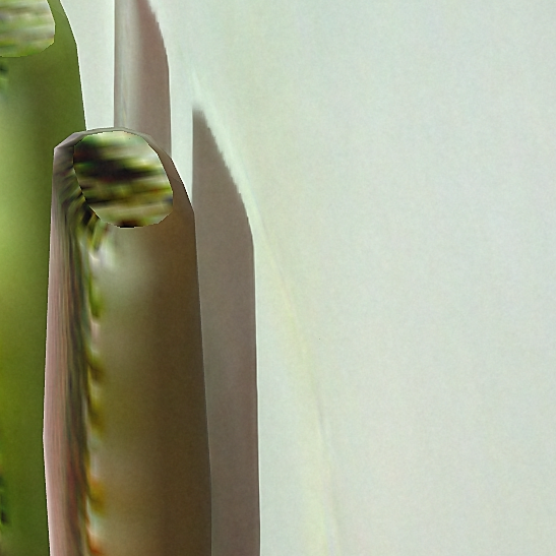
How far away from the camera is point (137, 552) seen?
1.230 feet

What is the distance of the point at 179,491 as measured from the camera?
37.2cm

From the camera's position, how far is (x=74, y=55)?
1.296 feet

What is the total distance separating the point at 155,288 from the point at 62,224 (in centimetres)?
1.6

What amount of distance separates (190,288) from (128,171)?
0.017 metres

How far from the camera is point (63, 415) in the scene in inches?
14.86

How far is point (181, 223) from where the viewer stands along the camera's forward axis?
359 mm

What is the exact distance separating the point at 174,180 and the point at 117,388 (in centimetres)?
2.6

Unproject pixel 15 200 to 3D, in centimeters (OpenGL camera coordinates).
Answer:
(-3.4, 1.0, -39.6)

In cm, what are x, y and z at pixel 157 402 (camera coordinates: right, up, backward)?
(-1.4, -1.5, -36.5)

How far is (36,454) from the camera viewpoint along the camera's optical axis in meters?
0.421

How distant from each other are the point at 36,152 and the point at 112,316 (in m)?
0.041

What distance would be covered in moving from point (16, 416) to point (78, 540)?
0.039m

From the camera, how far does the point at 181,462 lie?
1.215 feet

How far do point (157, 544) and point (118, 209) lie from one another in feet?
0.142

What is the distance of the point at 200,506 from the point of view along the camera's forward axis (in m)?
0.377

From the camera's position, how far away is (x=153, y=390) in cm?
36.4

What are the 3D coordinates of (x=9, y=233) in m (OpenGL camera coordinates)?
(-0.035, 0.006, -0.399)
